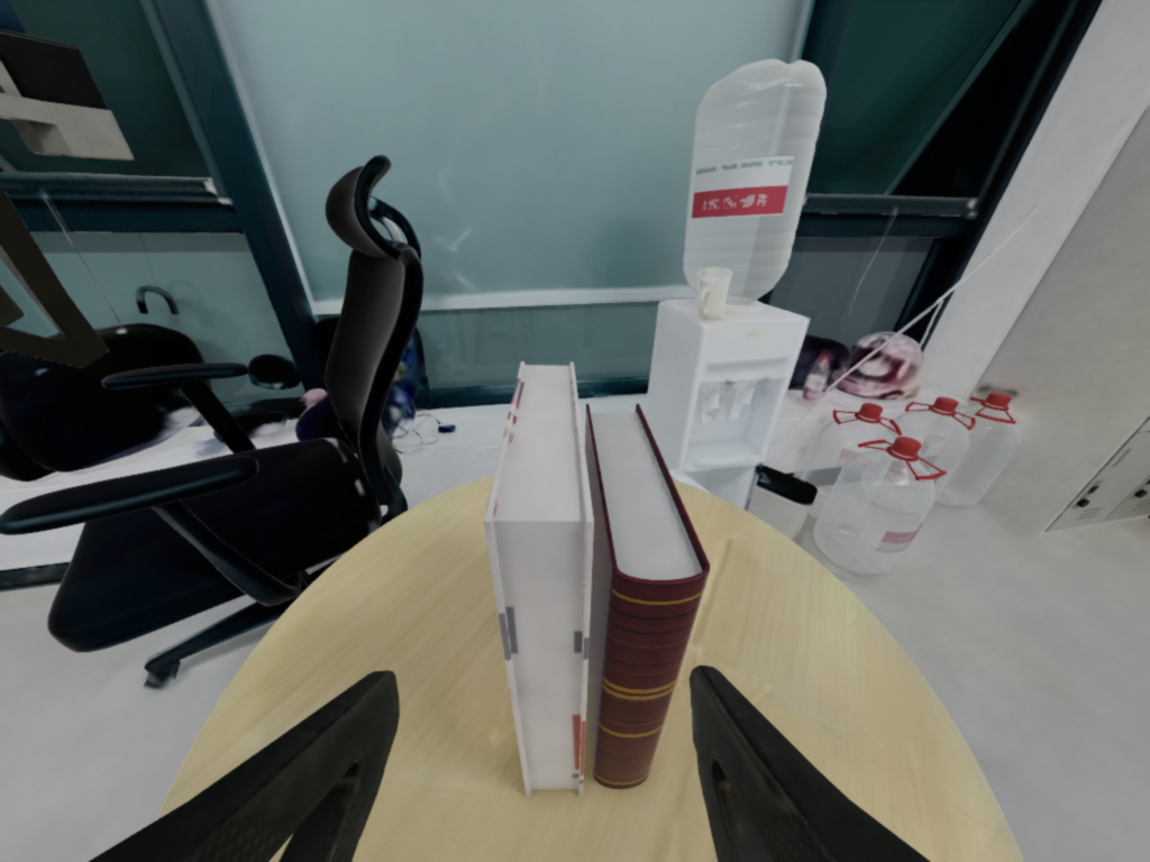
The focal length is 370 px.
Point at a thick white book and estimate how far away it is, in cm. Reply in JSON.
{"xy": [545, 696], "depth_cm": 19.7}
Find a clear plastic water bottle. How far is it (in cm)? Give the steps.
Position in the image: (877, 493)
Edge pixels: (846, 567), (911, 437)
Span in pixels = √((911 − 846)² + (567 − 437)²) = 145 px
Actual span ≈ 47.5 cm
Distance = focal length × actual span ÷ span in pixels = 370 × 47.5 ÷ 145 = 121.2 cm
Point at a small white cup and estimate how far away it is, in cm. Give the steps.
Position in the image: (709, 287)
Edge pixels: (714, 267), (714, 319)
Span in pixels = 319 − 267 = 52 px
Actual span ≈ 12.7 cm
Distance = focal length × actual span ÷ span in pixels = 370 × 12.7 ÷ 52 = 90.4 cm
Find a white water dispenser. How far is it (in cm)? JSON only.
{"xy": [735, 201], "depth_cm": 81.1}
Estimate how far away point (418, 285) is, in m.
0.700
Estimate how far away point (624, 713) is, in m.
0.202
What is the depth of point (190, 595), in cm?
66.6
